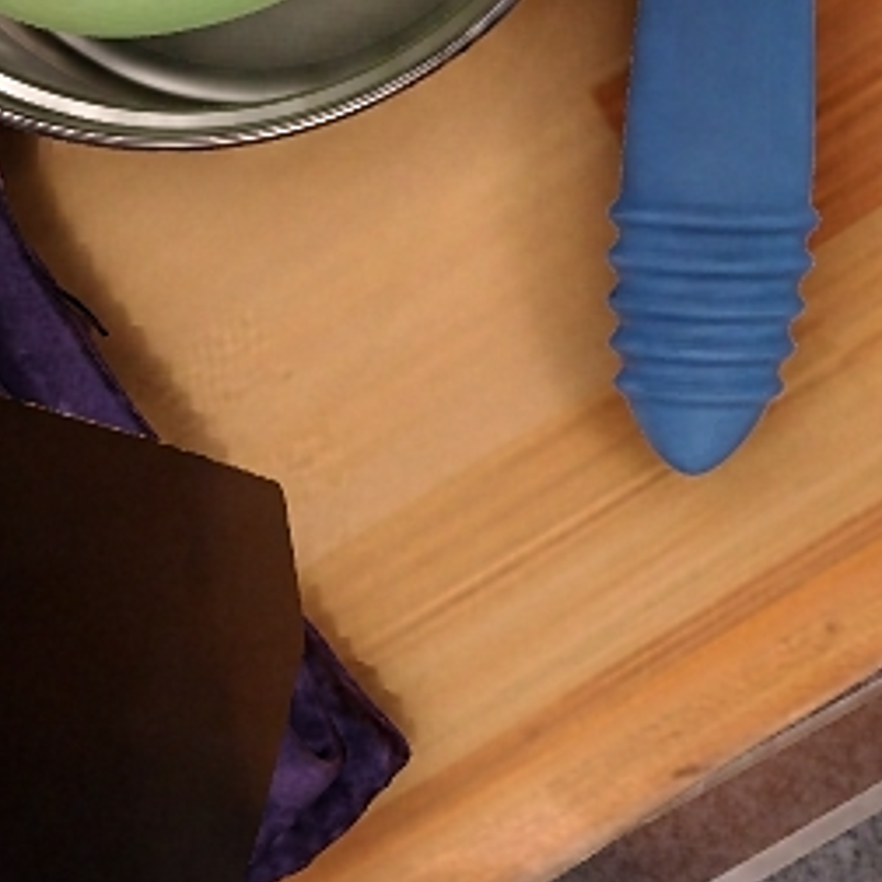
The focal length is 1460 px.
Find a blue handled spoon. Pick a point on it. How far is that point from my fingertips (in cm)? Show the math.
Where the fingertips would meet: at (609, 554), depth ~ 8.0 cm
Blue handled spoon: at (715, 299), depth ~ 16.3 cm
Ahead = object depth - fingertip depth = 16.3 - 8.0 = 8.3 cm
Right of the fingertips ~ 1.2 cm
Down from the fingertips ~ -1.7 cm
Distance = sqrt(ahead**2 + right**2 + down**2) = sqrt(8.3**2 + 1.2**2 + (-1.7)**2) = 8.6 cm
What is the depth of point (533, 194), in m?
0.18
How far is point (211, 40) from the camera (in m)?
0.18
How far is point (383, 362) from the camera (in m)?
0.18
